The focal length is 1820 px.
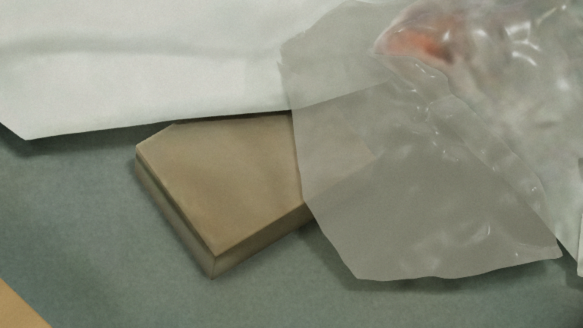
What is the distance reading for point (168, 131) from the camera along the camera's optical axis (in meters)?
1.086

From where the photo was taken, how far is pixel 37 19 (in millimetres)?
1113

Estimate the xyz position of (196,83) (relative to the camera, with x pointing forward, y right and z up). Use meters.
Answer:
(1.090, -0.057, 0.048)

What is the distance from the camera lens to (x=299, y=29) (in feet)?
3.616

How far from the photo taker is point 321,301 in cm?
109.8

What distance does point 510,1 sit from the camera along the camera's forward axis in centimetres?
107.6

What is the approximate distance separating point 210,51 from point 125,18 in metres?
0.058

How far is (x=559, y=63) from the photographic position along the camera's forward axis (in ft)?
3.504

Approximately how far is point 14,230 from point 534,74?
32.5 centimetres

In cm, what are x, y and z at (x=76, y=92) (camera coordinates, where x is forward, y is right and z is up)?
(109.2, -12.9, 4.3)

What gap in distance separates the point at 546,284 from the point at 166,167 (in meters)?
0.246

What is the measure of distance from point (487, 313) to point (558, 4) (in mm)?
193

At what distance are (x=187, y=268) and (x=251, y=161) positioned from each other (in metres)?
0.077

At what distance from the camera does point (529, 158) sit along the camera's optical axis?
3.540 feet

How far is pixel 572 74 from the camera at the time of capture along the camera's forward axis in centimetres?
106.8

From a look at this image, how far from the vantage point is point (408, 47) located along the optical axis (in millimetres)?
1064

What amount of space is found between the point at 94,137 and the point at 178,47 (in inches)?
3.14

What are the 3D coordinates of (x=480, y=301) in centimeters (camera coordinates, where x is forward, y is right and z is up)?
(111.1, 11.5, -8.4)
